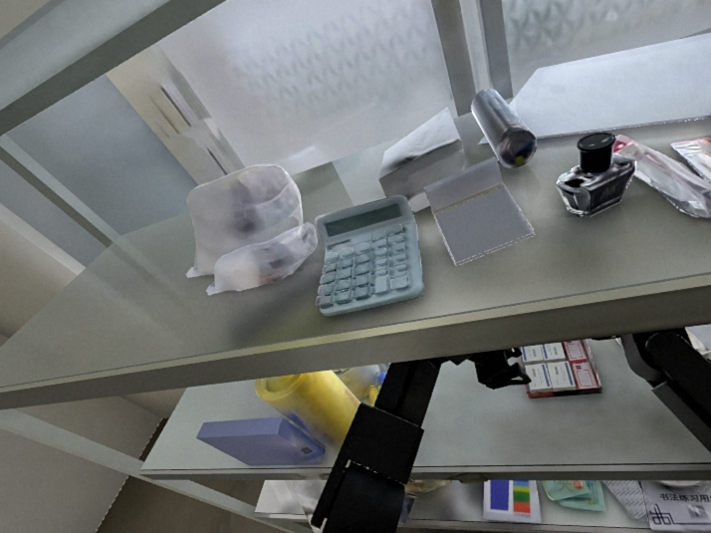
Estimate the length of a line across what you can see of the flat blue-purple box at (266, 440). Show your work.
Real span ≈ 22.1 cm
Endpoints: (205, 442), (314, 440)
Span in the image = √((314 - 205)² + (442 - 440)²) = 109 px
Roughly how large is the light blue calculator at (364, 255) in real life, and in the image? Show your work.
Real span ≈ 12.1 cm
Endpoints: (323, 264), (419, 244)
Span in the image = √((419 - 323)² + (264 - 244)²) = 98 px
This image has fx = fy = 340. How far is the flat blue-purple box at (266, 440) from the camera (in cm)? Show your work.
Depth = focal length × real span / span in the image = 340 × 22.1 / 109 = 68.9 cm
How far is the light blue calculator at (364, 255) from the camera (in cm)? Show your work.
Depth = focal length × real span / span in the image = 340 × 12.1 / 98 = 42.0 cm
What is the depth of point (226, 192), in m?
0.45
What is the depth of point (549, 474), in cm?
57.6
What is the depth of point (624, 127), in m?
0.41
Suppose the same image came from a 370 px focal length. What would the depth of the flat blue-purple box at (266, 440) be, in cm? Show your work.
Depth = focal length × real span / span in the image = 370 × 22.1 / 109 = 75.0 cm
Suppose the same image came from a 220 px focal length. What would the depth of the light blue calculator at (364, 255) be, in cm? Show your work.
Depth = focal length × real span / span in the image = 220 × 12.1 / 98 = 27.2 cm
